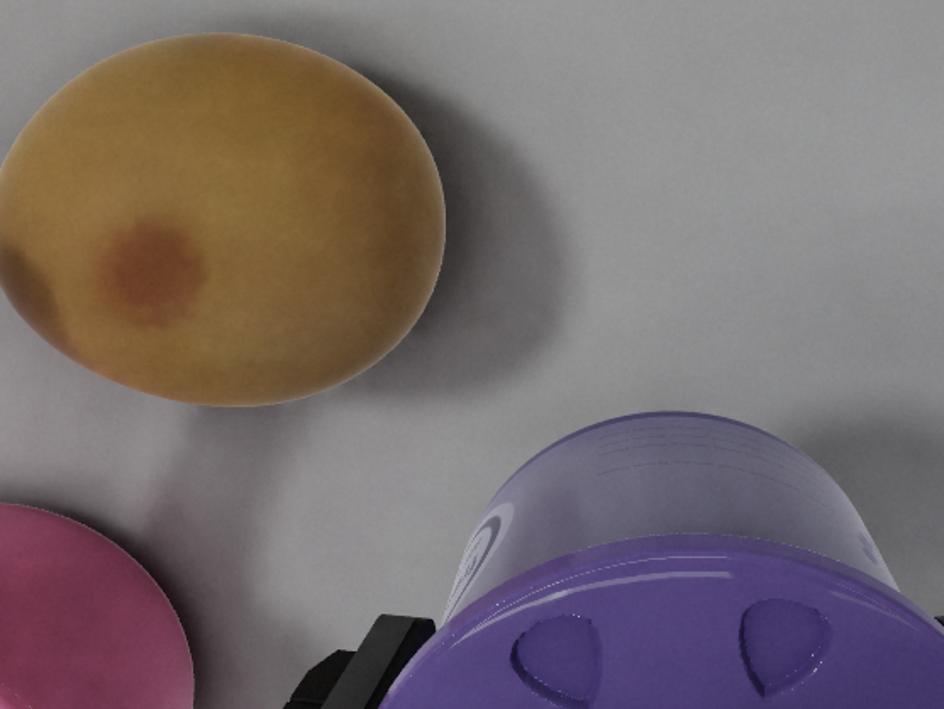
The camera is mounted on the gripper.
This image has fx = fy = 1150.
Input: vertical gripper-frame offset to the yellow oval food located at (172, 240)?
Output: up: 0.055 m
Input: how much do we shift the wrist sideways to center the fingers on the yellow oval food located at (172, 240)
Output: left: 0.075 m
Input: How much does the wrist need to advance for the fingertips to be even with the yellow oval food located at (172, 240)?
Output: 0.022 m
